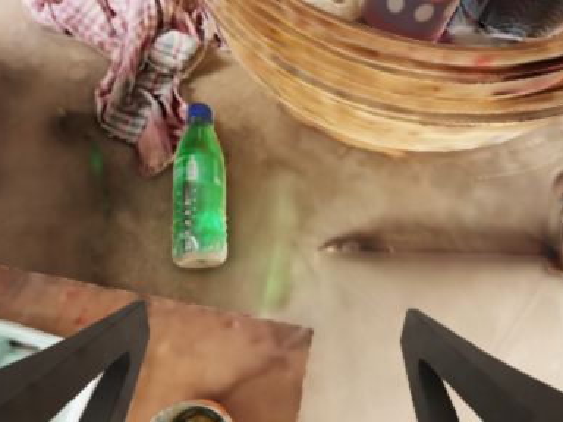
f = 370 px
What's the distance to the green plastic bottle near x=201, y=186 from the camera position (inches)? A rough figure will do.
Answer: 14
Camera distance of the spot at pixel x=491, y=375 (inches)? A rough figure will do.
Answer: 3
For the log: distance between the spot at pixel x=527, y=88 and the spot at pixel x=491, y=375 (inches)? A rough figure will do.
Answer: 14
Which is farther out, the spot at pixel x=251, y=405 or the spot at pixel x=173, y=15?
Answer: spot at pixel x=173, y=15
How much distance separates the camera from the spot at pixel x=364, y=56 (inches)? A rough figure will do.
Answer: 11
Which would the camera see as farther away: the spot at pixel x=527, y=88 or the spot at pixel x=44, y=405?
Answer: spot at pixel x=527, y=88
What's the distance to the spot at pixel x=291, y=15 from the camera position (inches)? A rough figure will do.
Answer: 11
